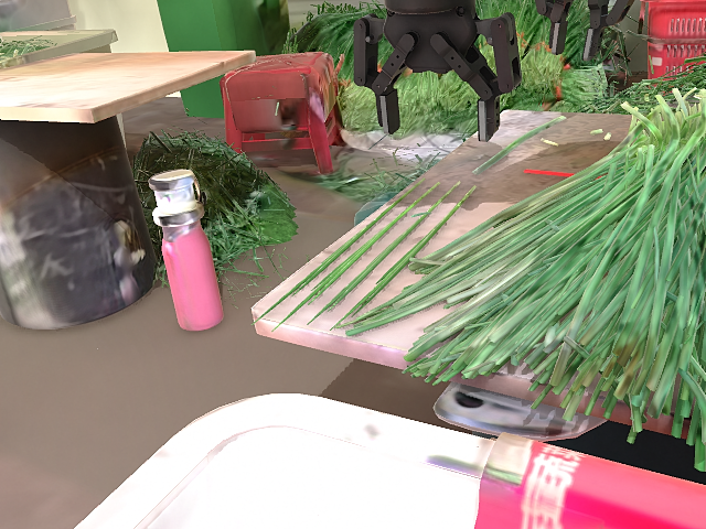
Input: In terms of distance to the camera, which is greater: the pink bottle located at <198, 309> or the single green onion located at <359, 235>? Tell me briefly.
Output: Probably the pink bottle.
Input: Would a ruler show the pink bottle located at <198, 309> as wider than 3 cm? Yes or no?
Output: yes
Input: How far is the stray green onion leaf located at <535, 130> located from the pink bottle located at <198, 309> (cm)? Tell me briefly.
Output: About 58.0 cm apart.
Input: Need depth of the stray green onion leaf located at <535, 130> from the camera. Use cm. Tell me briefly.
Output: It's roughly 92.7 cm from the lens.
